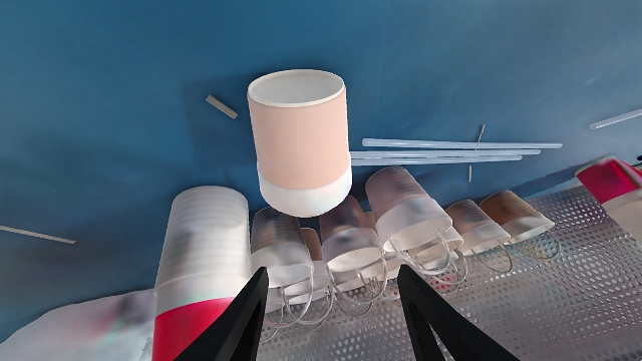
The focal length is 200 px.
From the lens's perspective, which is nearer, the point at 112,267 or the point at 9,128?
the point at 9,128

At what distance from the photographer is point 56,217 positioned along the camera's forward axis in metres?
0.187

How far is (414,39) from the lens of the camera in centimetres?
13.7

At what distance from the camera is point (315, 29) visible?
0.396ft

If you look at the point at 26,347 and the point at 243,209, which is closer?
the point at 243,209

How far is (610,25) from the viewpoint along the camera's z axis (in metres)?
0.161

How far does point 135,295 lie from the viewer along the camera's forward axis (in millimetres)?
330

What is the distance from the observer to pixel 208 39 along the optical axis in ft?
0.372

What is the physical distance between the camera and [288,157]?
11.3 centimetres

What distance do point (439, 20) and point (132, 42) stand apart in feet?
0.596

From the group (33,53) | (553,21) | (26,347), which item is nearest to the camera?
(33,53)

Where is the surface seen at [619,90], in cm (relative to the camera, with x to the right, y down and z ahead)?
(33.1, -10.0, 22.4)

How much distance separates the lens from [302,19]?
0.116m

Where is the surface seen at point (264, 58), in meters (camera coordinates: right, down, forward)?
(-0.035, -0.076, 0.126)

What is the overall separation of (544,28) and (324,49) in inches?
6.63

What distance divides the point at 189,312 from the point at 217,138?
0.125m

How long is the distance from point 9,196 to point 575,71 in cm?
49.9
